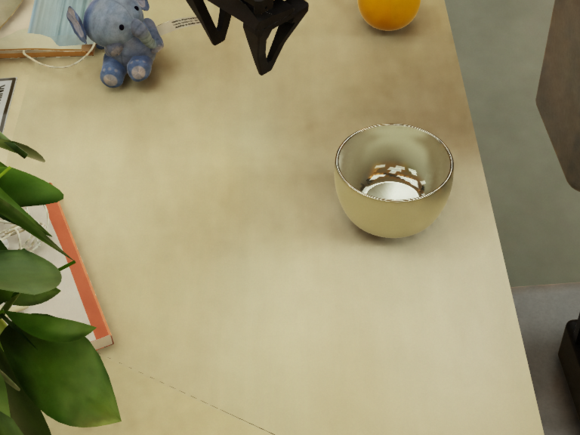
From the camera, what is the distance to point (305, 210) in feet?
3.093

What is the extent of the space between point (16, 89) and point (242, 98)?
0.259 m

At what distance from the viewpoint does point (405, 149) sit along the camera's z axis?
94.3 cm

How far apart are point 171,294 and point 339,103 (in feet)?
1.041

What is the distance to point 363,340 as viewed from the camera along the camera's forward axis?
827 millimetres

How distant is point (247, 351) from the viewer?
0.823 meters

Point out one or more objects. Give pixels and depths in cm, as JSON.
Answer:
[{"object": "blue plush toy", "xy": [133, 35], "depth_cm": 106.5}, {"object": "green plant", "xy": [61, 362], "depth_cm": 58.0}, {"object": "bowl", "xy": [411, 189], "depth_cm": 93.9}]

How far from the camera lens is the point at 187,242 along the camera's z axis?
91.6 centimetres

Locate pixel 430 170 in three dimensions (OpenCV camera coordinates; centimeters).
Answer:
(13.7, -4.6, 93.3)

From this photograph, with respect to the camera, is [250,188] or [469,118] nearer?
[250,188]

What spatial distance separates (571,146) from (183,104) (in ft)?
1.377

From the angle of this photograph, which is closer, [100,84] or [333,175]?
[333,175]

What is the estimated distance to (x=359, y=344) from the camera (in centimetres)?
82.5

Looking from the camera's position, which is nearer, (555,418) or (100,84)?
(100,84)

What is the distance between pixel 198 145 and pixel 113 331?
25.4 centimetres

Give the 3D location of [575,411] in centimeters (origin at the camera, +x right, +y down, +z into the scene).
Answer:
(42.3, 28.6, 141.2)

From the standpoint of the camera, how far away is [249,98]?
1070 millimetres

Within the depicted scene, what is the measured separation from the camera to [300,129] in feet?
3.379
